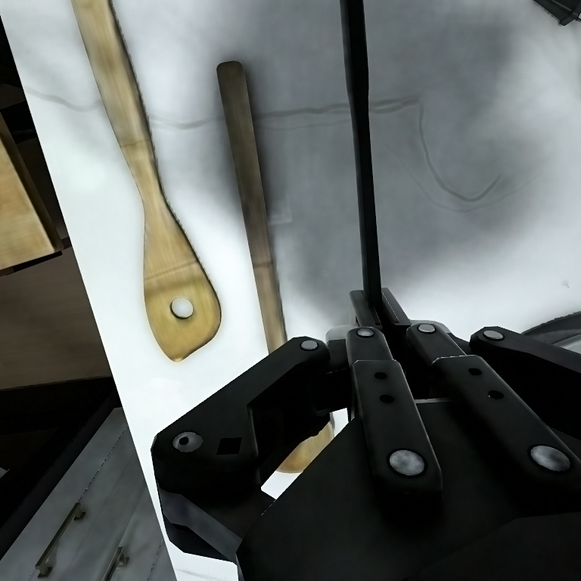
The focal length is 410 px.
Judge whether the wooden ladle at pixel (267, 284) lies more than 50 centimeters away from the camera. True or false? false
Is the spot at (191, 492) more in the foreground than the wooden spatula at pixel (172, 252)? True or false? true
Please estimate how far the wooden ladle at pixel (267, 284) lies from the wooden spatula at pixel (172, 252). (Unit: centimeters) about 7.9 centimeters
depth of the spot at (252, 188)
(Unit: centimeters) about 29.2 centimeters
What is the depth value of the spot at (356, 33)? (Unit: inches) about 6.1 inches
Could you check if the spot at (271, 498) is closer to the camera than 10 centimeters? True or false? true
